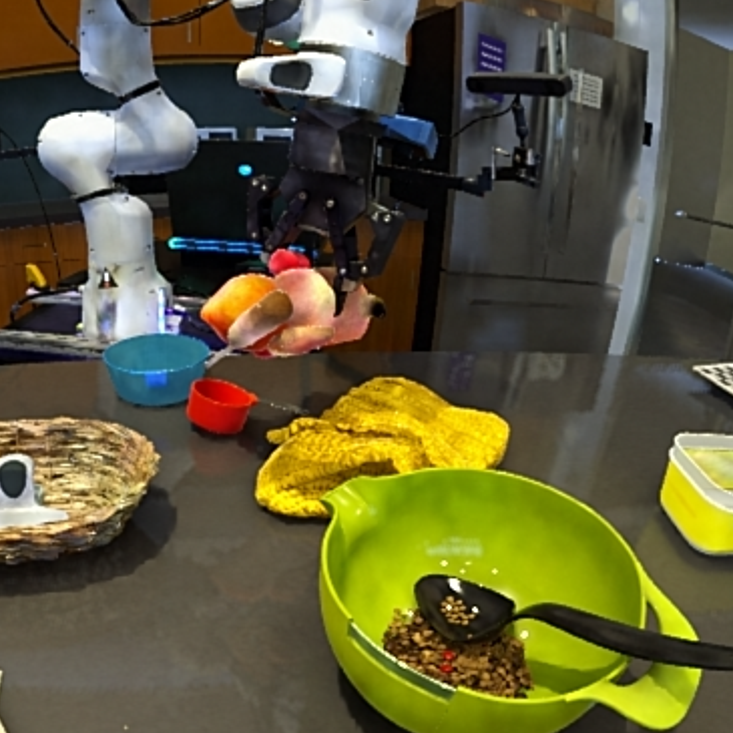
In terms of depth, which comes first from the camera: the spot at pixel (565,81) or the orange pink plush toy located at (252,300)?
The orange pink plush toy located at (252,300).
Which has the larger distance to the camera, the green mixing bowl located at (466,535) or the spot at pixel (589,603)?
The green mixing bowl located at (466,535).
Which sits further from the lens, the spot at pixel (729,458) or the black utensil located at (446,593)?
The spot at pixel (729,458).
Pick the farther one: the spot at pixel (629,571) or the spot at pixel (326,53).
The spot at pixel (326,53).
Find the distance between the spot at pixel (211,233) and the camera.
1.517 m.
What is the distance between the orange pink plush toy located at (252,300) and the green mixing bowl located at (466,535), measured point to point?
0.239 m.
